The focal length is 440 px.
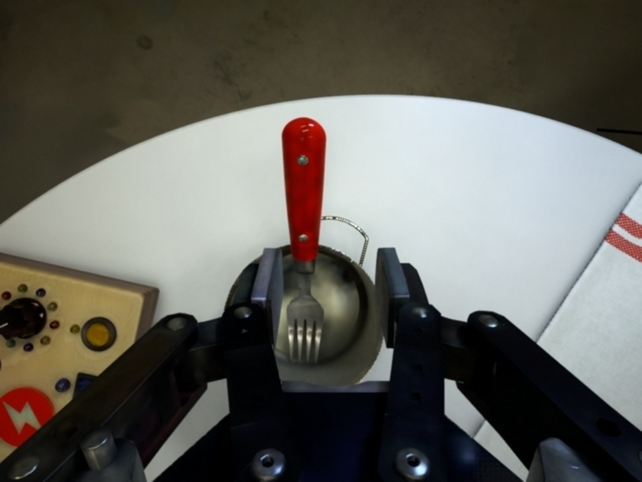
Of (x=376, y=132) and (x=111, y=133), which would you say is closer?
(x=376, y=132)

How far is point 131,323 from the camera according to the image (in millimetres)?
294

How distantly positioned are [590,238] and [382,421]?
29.8 cm

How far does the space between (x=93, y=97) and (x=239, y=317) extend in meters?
1.11

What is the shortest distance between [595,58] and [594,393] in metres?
1.22

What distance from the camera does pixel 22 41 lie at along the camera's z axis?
1.03 meters

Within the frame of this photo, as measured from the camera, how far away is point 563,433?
9.7 centimetres

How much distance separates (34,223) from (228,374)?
29.2 cm

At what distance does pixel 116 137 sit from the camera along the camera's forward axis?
1044mm

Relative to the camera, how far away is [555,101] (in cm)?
105.5

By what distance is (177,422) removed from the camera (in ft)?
0.40

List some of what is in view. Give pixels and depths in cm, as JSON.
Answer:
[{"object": "red-handled utensil", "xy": [305, 145], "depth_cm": 19.1}]

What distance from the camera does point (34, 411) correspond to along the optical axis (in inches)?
11.49

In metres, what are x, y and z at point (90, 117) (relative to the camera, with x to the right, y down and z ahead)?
(-0.545, -0.292, 1.042)

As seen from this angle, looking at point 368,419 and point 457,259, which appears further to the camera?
point 457,259

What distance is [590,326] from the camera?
12.73 inches

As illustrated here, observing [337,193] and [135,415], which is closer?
[135,415]

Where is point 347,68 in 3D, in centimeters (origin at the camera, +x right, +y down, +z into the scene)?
(6.2, -41.0, 104.6)
